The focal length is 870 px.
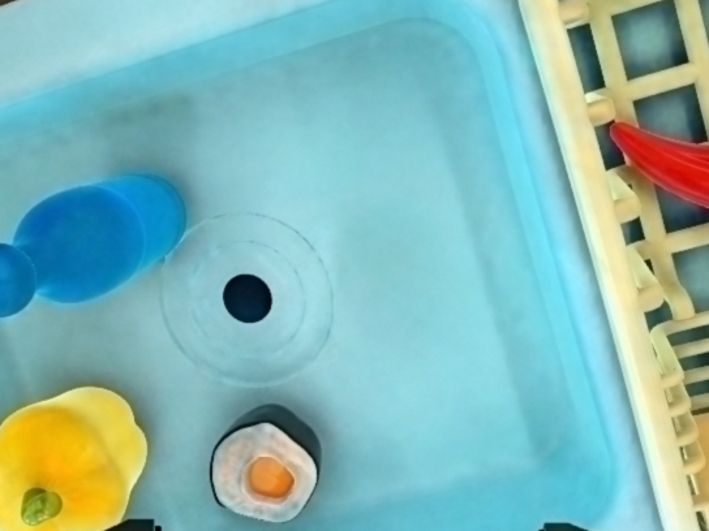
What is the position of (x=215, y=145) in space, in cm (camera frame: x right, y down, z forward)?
(-4.7, -4.1, 29.2)

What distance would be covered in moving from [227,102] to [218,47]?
48 mm

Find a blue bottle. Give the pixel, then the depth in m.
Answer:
(123, 234), 0.234 m

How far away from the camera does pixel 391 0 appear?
0.799 feet

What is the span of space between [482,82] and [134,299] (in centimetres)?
14.1

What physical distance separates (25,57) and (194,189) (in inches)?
3.09

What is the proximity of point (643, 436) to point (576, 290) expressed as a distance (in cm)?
4.1

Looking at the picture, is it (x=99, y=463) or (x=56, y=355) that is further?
(x=56, y=355)

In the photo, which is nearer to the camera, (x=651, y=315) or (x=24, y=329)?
(x=651, y=315)

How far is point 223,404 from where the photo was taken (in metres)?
0.311

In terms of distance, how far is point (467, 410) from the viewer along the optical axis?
303 millimetres

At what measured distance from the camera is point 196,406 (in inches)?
12.27

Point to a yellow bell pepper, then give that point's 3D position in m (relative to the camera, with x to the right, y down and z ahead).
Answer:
(44, 492), at (-0.094, 0.069, 0.260)

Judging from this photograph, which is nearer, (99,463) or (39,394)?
(99,463)

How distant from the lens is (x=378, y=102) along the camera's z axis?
0.933 ft

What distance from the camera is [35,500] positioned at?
10.18 inches

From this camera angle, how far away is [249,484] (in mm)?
284

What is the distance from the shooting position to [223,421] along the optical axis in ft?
1.023

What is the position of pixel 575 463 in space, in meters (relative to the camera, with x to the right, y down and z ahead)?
(0.069, 0.062, 0.281)
